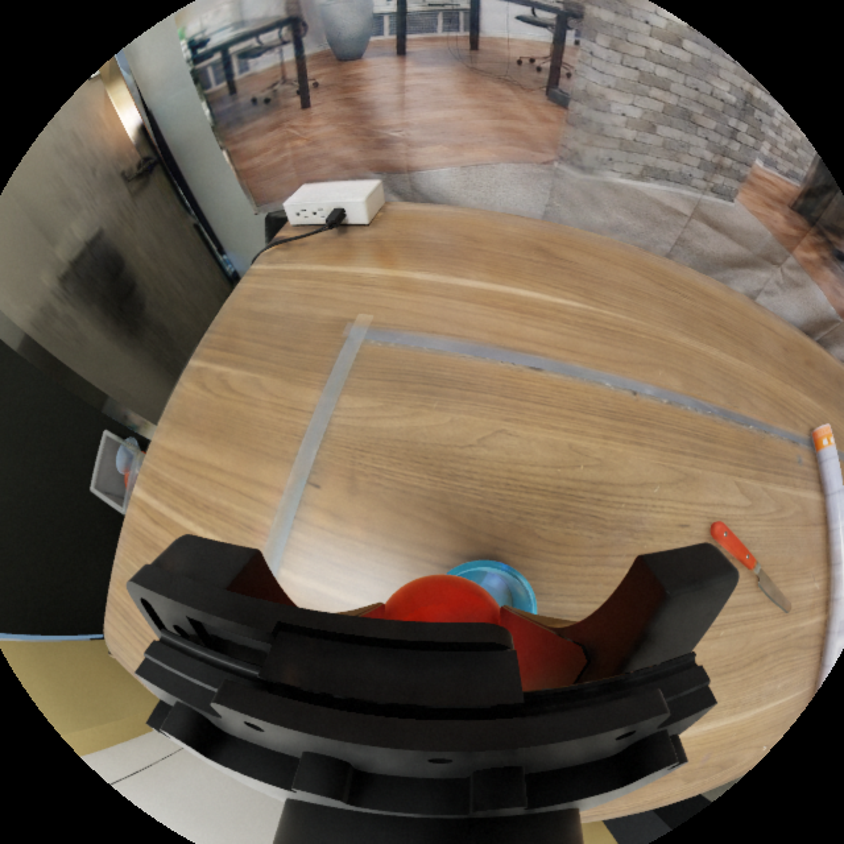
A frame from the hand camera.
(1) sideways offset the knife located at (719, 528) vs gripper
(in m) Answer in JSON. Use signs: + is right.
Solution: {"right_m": 0.273}
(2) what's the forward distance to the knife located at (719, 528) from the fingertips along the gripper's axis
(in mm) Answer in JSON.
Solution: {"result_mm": 88}
